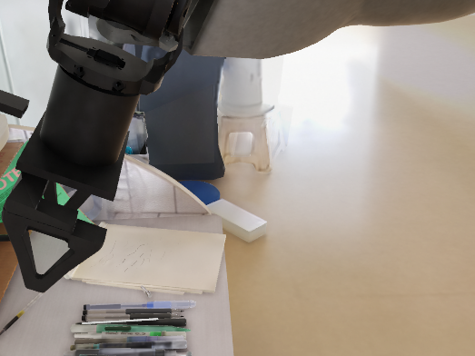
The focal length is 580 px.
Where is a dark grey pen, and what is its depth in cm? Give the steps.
Position in the image: (142, 316)
Opposite edges: (80, 318), (177, 315)
Size in pixels = √((177 − 80)² + (318 − 315)²) = 97 px
Real size ≈ 11.5 cm
Depth = focal length × real size / size in pixels = 580 × 11.5 / 97 = 68.8 cm
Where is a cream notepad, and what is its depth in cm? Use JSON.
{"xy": [162, 265], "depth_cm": 77.5}
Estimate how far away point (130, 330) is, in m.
0.67
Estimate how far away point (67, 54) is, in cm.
35.5
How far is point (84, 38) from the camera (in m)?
0.39
